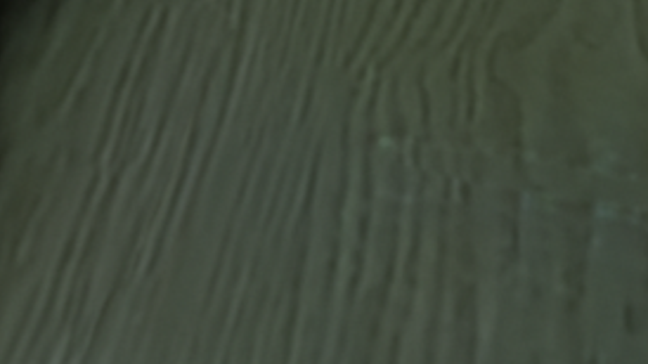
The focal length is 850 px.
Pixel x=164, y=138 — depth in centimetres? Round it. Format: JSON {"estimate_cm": 25}
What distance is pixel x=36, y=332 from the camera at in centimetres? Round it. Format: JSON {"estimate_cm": 21}
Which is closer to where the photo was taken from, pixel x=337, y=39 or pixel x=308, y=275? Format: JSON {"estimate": "pixel x=308, y=275"}
